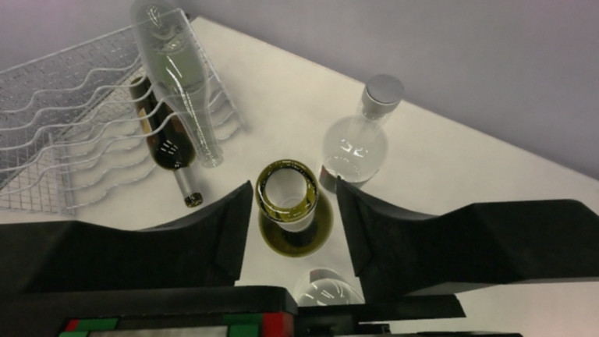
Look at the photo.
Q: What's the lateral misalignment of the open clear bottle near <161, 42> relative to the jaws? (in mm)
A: 178 mm to the left
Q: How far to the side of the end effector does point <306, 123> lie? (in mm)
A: 30 mm to the right
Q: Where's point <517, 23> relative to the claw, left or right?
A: Right
